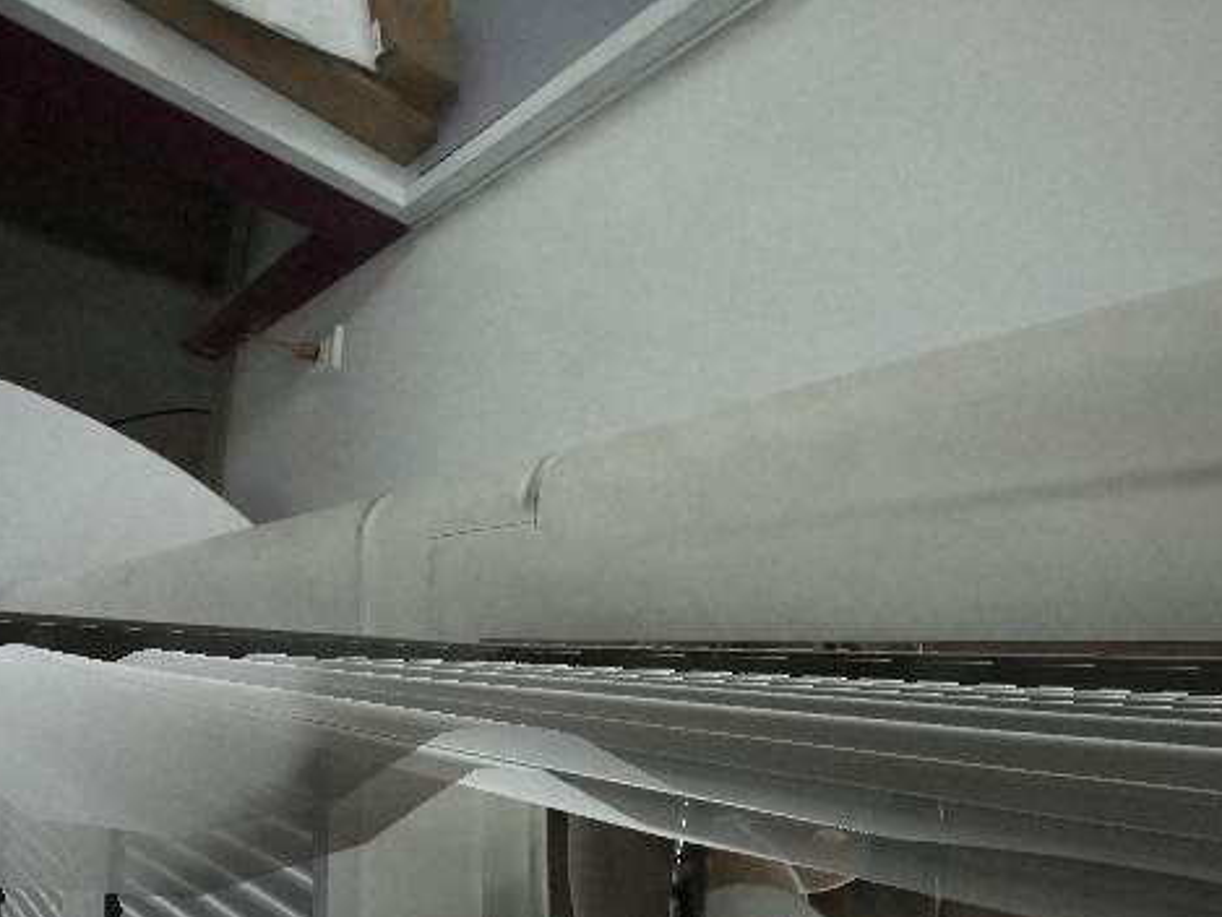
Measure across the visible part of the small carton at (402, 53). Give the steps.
Actual size ≈ 9.2 cm
Edge pixels: (373, 53), (455, 53)
Apparent size = 455 − 373 = 82 px
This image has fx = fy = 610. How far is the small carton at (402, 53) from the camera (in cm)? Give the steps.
Depth = focal length × actual size ÷ apparent size = 610 × 9.2 ÷ 82 = 68.4 cm
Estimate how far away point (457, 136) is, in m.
0.714
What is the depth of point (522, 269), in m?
0.682
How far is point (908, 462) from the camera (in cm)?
7.3
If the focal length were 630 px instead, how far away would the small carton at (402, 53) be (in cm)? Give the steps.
Depth = focal length × actual size ÷ apparent size = 630 × 9.2 ÷ 82 = 70.7 cm
